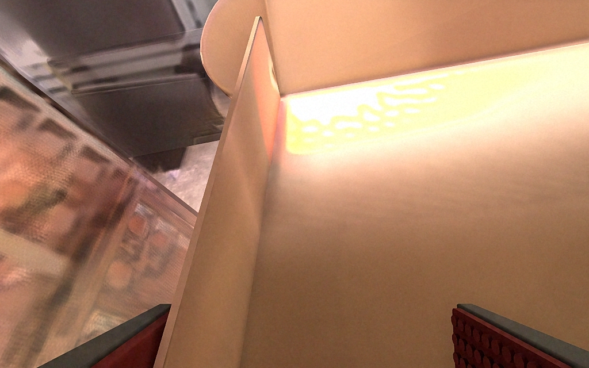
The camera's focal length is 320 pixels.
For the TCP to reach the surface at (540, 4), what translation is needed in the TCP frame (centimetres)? right 15.3 cm, up 17.5 cm, forward 8.4 cm
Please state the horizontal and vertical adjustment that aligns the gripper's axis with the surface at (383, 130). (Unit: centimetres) right 5.1 cm, up 9.5 cm
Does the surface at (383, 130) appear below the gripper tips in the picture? no
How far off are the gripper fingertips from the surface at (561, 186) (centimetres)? 14.5 cm
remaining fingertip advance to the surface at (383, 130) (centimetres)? 9.5 cm
